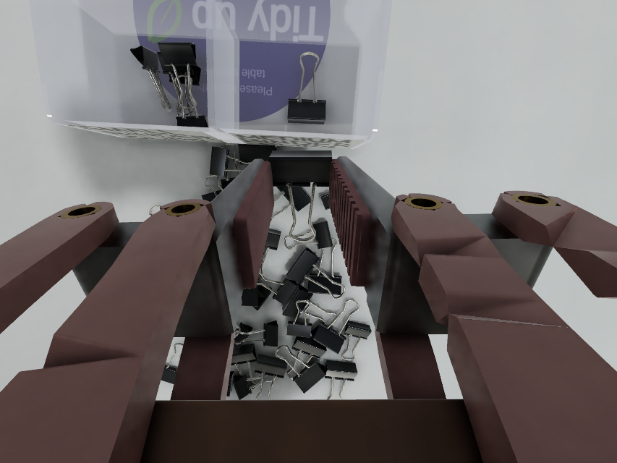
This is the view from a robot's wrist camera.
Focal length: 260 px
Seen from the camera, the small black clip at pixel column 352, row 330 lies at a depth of 20.9 cm.
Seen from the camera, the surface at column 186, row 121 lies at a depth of 16.9 cm.
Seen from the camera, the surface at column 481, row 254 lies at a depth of 3.2 cm.
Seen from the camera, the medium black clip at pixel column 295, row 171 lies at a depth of 10.6 cm.
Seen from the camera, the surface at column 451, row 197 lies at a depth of 19.7 cm.
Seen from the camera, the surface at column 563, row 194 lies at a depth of 20.0 cm.
